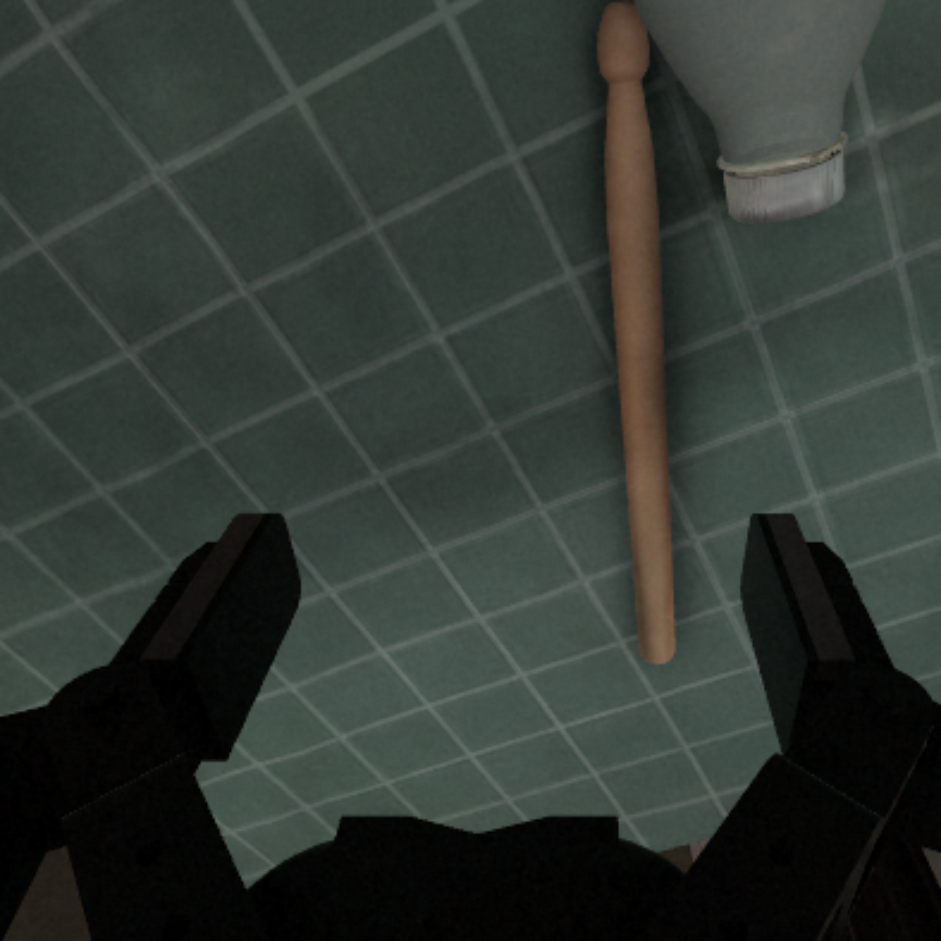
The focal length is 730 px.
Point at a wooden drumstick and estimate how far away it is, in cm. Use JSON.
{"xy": [636, 275], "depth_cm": 21.8}
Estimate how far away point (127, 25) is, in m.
0.196
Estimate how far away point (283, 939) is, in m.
0.071
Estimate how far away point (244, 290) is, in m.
0.237
